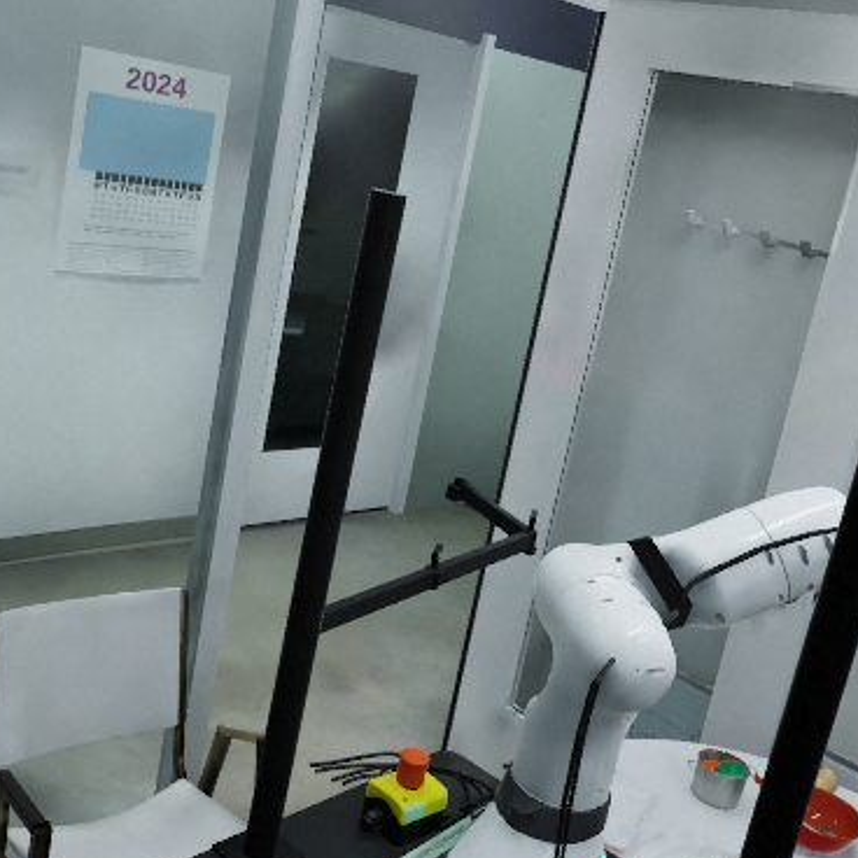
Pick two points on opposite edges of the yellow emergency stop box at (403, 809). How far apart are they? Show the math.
Physical size ≈ 10.0 cm
Edges: (361, 809), (442, 809)
Apparent size = 442 - 361 = 81 px
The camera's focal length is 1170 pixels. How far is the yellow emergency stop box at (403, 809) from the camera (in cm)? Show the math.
Distance from the camera = focal length * physical size / apparent size = 1170 * 10.0 / 81 = 144.4 cm
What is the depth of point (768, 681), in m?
2.55
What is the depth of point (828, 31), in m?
2.44
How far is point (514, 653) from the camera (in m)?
3.11
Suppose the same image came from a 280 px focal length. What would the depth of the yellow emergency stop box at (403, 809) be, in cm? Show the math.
Distance from the camera = focal length * physical size / apparent size = 280 * 10.0 / 81 = 34.6 cm
